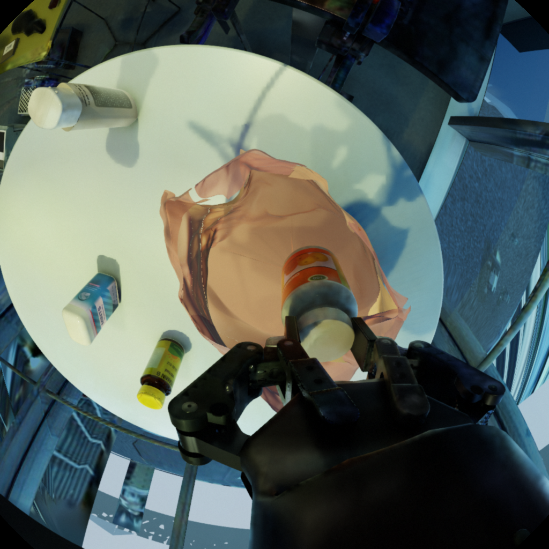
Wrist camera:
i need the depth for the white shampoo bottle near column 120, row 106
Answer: ~16.8 centimeters
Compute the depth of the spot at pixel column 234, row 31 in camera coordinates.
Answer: ~81.7 centimeters
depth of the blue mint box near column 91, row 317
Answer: ~25.2 centimeters
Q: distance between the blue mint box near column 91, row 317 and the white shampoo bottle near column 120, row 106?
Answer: ~24.2 centimeters
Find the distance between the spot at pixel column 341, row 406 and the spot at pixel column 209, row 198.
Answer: ~23.9 centimeters
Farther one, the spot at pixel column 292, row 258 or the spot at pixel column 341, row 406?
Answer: the spot at pixel column 292, row 258
